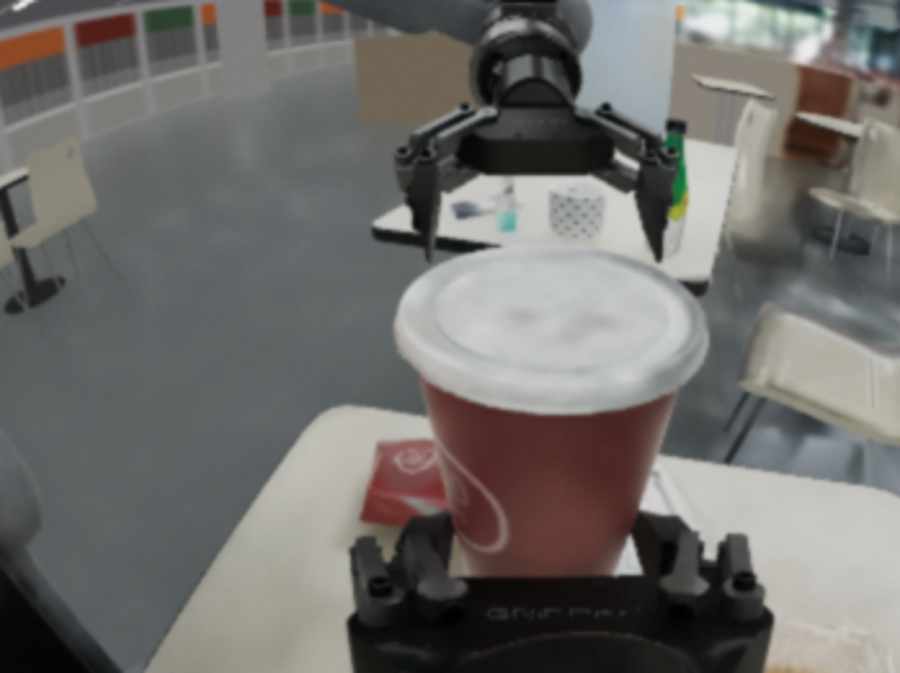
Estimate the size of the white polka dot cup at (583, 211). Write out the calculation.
Actual size ~ 8.8 cm
Edge pixels: (549, 211), (605, 211)
Apparent size = 605 - 549 = 56 px
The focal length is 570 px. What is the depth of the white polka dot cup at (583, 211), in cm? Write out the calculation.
Distance from the camera = focal length * actual size / apparent size = 570 * 8.8 / 56 = 89.6 cm
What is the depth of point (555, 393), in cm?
12.7
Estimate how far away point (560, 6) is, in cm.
35.2
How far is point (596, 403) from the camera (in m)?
0.129
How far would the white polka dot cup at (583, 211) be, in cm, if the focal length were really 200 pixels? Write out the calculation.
Distance from the camera = focal length * actual size / apparent size = 200 * 8.8 / 56 = 31.4 cm
